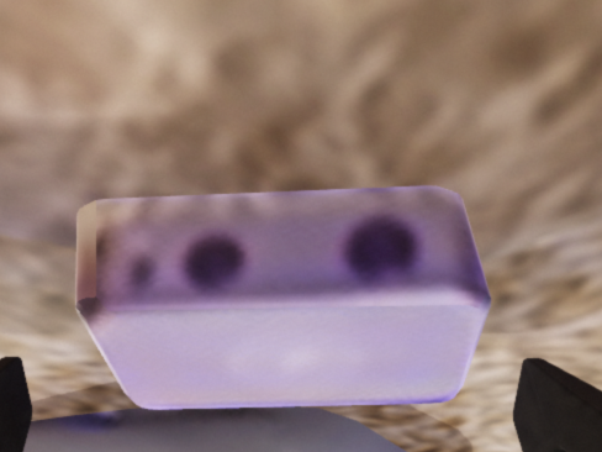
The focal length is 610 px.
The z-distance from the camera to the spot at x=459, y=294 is 102 millimetres.
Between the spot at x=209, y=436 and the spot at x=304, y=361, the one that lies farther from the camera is the spot at x=209, y=436.
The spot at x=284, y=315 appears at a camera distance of 103 millimetres.
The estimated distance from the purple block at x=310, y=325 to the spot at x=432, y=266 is 23 millimetres.
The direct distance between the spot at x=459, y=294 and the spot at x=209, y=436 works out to 104 millimetres.
